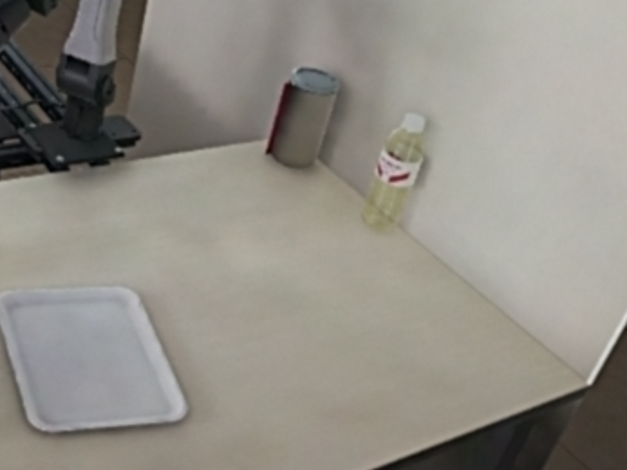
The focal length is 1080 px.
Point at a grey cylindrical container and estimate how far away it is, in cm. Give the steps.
Position in the image: (297, 152)
Edges: (286, 166), (316, 69)
Size in the image = sqrt((316 - 286)^2 + (166 - 69)^2) = 102 px
Actual size: about 16.7 cm
Distance from the camera = focal length * actual size / size in the image = 1080 * 16.7 / 102 = 176.8 cm
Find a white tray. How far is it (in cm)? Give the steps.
Position in the image: (76, 358)
Edges: (11, 363), (162, 350)
Size in the image = sqrt((162 - 11)^2 + (363 - 350)^2) = 152 px
Actual size: about 19.3 cm
Distance from the camera = focal length * actual size / size in the image = 1080 * 19.3 / 152 = 137.1 cm
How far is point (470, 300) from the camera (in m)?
1.60
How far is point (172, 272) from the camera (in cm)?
151.7
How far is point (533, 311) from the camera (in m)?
1.55
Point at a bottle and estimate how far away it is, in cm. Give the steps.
Position in the image: (382, 217)
Edges: (373, 229), (417, 115)
Size in the image = sqrt((417 - 373)^2 + (229 - 115)^2) = 122 px
Actual size: about 19.4 cm
Distance from the camera = focal length * actual size / size in the image = 1080 * 19.4 / 122 = 171.7 cm
